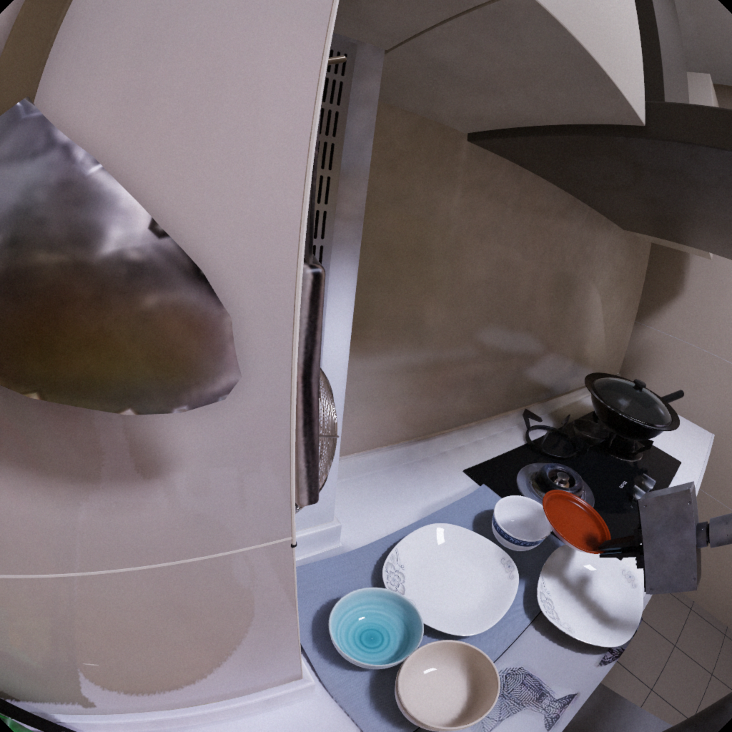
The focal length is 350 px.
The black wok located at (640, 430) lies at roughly 75 cm from the camera.
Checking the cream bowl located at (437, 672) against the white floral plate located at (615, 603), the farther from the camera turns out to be the white floral plate.
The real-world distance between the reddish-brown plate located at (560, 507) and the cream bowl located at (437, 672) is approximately 33 cm.
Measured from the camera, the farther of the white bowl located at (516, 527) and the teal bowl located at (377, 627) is the white bowl.
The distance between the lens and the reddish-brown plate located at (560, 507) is 50 cm.
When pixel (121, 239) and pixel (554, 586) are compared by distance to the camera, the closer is pixel (121, 239).
